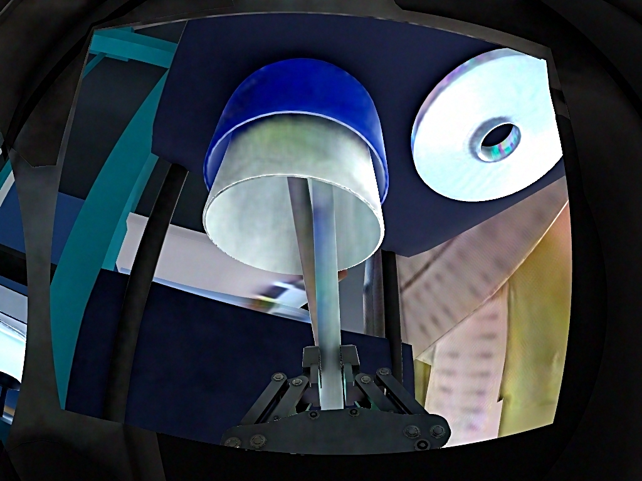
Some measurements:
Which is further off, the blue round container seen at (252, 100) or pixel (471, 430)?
pixel (471, 430)
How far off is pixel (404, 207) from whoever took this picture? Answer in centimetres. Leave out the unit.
31.6
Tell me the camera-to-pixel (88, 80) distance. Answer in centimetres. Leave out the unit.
61.9
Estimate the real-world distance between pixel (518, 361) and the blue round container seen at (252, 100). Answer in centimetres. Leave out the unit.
62.8
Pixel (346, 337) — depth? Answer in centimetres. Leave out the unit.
31.3
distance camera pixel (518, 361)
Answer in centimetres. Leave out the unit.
49.5
